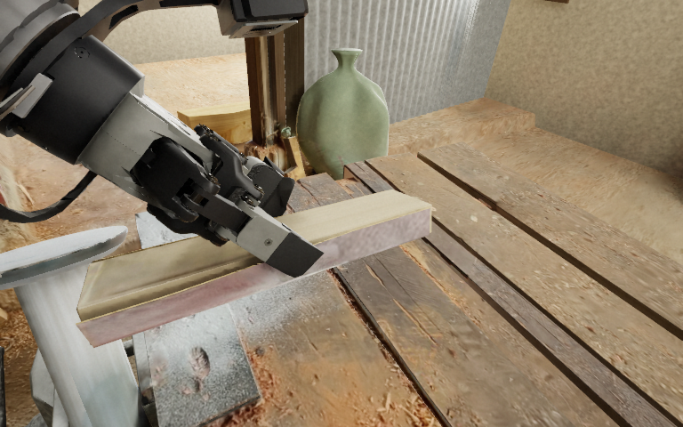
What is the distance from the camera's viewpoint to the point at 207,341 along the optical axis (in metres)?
0.425

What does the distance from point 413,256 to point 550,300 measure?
200 mm

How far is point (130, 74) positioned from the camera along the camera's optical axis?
0.566ft

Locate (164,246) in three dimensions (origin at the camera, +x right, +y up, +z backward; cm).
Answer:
(-11.1, -2.1, -23.3)

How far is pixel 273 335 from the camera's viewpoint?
446 mm

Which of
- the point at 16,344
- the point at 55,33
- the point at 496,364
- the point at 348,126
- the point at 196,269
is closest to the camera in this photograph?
the point at 55,33

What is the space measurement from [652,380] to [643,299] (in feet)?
0.474

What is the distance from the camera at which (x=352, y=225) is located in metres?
0.239

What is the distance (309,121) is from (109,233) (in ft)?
4.878

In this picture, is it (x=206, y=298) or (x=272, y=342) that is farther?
(x=272, y=342)

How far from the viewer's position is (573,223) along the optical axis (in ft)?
2.228

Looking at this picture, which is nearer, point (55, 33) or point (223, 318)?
point (55, 33)

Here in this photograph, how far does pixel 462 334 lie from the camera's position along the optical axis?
0.465 m

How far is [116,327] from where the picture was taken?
0.586ft

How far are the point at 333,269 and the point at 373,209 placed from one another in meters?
0.308

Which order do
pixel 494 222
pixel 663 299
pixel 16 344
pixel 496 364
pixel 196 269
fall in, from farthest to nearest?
pixel 16 344, pixel 494 222, pixel 663 299, pixel 496 364, pixel 196 269

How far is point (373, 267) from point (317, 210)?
0.299 metres

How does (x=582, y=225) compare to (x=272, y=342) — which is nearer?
(x=272, y=342)

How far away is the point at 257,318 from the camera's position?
1.529 feet

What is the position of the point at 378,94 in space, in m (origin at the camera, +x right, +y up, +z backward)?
(0.175, 0.564, -1.765)

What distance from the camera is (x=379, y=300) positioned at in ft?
1.644

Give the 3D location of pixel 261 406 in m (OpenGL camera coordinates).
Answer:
(-0.080, -0.195, -0.376)

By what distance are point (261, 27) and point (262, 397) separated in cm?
34.3
